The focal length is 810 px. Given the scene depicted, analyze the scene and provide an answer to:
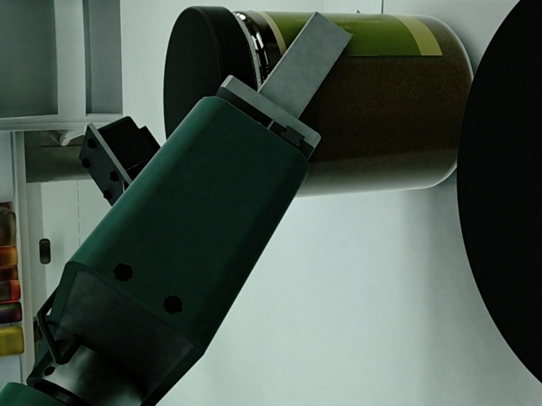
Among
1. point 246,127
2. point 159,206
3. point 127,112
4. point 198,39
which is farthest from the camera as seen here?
point 127,112

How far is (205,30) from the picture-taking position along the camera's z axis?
1.039 ft

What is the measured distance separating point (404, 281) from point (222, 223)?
0.215 m

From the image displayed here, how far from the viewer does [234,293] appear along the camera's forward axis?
0.759 ft

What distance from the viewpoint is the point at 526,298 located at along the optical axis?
0.162m

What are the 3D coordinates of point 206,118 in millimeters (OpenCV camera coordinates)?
(-20, -26, 251)

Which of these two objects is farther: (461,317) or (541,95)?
(461,317)

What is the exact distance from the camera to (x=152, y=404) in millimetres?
280

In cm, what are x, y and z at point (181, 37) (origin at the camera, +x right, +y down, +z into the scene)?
(-3.8, -7.1, 34.6)

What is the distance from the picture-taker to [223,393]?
0.719m

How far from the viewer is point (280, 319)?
0.589m

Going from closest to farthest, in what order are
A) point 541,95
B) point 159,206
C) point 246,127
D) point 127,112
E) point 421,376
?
point 541,95
point 159,206
point 246,127
point 421,376
point 127,112

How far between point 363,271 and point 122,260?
0.880 feet

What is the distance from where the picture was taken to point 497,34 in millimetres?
164

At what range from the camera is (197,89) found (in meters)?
0.330

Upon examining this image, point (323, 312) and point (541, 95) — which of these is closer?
point (541, 95)

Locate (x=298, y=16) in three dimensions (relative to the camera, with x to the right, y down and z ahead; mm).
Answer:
(12, -79, 339)

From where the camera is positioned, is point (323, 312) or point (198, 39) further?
point (323, 312)

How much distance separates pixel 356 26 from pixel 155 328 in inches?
6.85

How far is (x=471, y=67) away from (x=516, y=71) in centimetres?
21.3

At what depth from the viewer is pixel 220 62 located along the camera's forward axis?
0.306m

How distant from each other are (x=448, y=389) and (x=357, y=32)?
18.3 cm

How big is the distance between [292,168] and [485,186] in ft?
0.302
